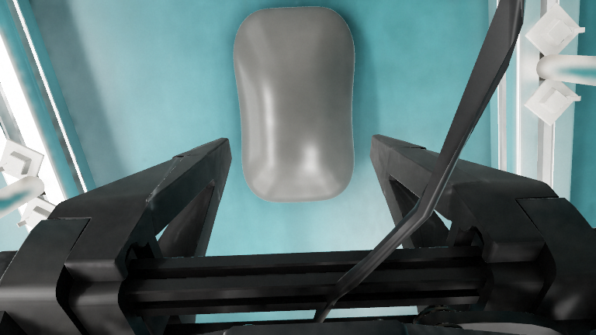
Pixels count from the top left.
Q1. The mouse at pixel x=284, y=127: how long?
(A) 0.155 m
(B) 0.102 m
A1. (B)

Q2. How far away does the mouse at pixel x=284, y=127 sit from the point where this was shot?
(A) 0.189 m
(B) 0.339 m
A2. (A)

Q3. How much is the width of the mouse at pixel x=284, y=127?
(A) 0.058 m
(B) 0.118 m
(C) 0.029 m
A3. (A)

